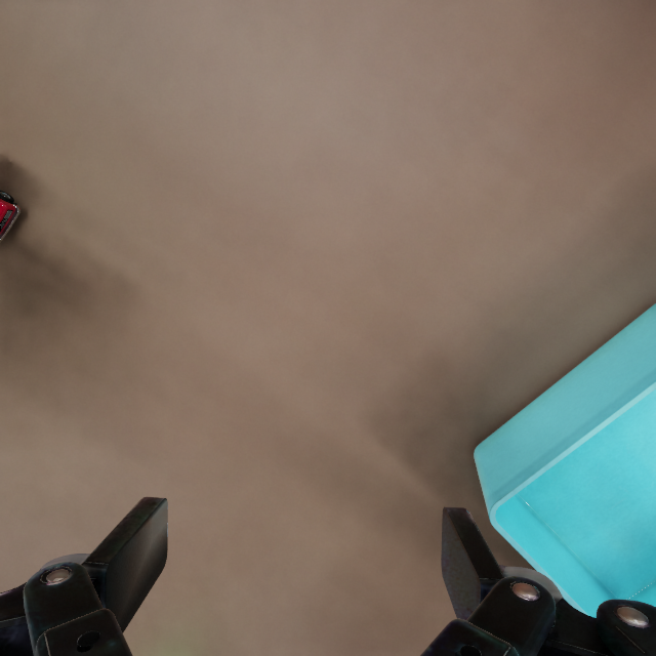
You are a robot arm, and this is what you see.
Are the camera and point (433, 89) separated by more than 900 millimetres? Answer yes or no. no
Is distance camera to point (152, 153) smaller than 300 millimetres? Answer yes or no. no
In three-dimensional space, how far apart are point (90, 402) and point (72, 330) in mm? about 74 millimetres
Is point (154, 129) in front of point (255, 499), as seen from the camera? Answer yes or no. yes
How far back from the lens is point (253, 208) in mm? about 405 millimetres
